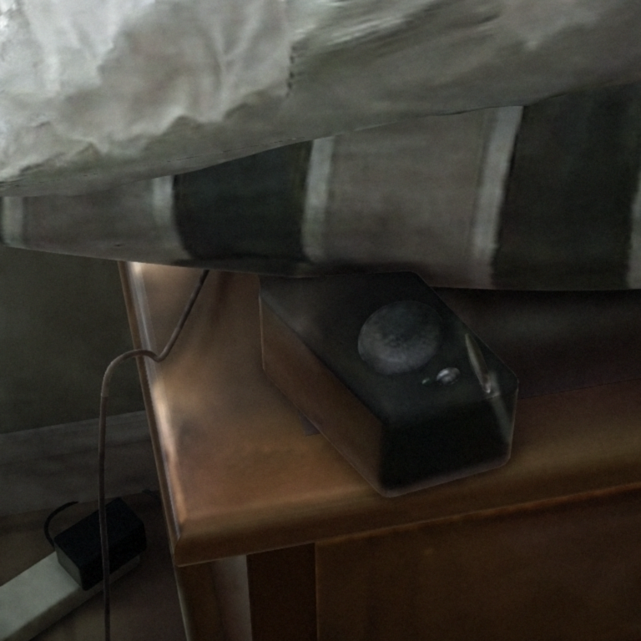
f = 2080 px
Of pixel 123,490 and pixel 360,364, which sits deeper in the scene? Pixel 123,490.
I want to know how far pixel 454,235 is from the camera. 115.1 cm.
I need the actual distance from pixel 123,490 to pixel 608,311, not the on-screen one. 77.8 cm.
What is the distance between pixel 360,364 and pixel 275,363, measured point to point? 7.8 cm.
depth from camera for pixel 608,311 122.1 cm.
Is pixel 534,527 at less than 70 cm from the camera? No.
